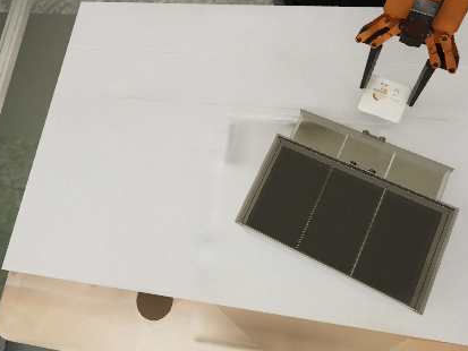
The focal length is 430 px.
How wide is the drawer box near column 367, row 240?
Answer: approximately 23.0 centimeters
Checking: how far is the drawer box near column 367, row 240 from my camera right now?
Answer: approximately 49.6 centimeters
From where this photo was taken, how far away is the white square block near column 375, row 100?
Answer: approximately 57.8 centimeters
